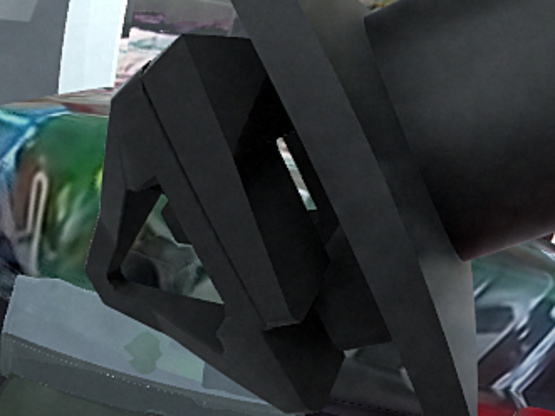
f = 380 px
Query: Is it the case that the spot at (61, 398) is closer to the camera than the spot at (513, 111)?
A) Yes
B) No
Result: B
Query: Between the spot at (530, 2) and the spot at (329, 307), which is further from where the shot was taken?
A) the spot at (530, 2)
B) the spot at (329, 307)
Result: B
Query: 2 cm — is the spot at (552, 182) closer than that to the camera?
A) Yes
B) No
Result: B
